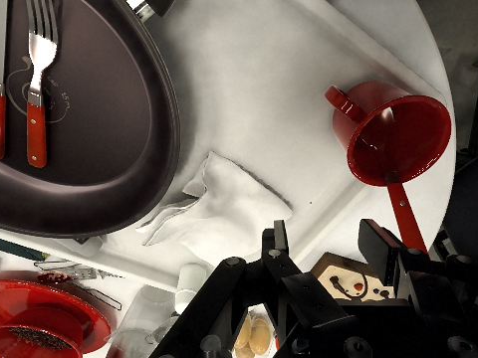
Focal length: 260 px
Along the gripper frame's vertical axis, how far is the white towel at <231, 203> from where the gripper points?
4.6 cm down
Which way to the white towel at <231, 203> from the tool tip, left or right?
left
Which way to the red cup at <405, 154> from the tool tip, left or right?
right
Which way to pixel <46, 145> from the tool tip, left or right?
left
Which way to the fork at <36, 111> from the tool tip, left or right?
left
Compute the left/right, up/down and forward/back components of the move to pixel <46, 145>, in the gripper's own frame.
29.3 cm left; 3.4 cm up; 15.4 cm forward
